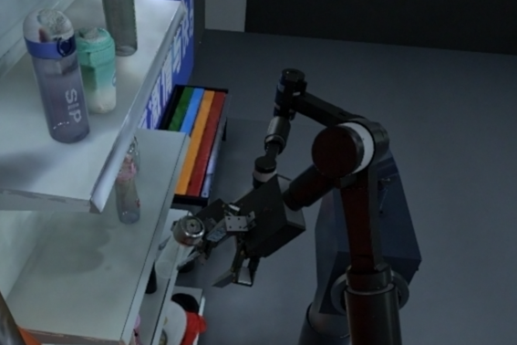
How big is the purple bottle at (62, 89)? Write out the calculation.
True span ≈ 22.5 cm
Opposite edges: (42, 8), (76, 143)
Span in pixels = √((76 - 42)² + (143 - 8)²) = 139 px
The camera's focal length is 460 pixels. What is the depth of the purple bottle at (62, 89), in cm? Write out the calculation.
Depth = focal length · true span / span in pixels = 460 · 22.5 / 139 = 74.5 cm
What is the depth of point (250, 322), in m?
2.39
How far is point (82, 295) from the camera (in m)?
1.16
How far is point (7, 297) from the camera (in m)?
1.14
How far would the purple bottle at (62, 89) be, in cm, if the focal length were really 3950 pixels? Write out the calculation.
Depth = focal length · true span / span in pixels = 3950 · 22.5 / 139 = 639.4 cm
